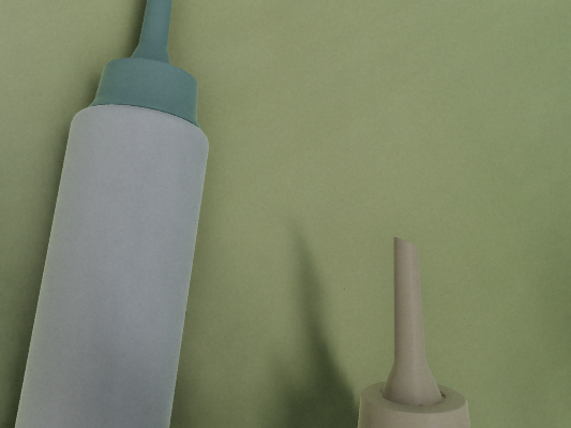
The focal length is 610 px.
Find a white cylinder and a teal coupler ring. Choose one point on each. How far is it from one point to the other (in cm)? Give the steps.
White cylinder: at (89, 344), depth ≈ 15.8 cm
Teal coupler ring: at (141, 86), depth ≈ 17.5 cm
Gap across the image ≈ 7.1 cm
Depth gap = 17.5 − 15.8 = 1.7 cm
Total distance = √(gap across the image² + depth gap²) = √(7.1² + 1.7²) = 7.3 cm
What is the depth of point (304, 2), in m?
0.237
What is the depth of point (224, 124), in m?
0.223
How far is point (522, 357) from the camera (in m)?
0.274
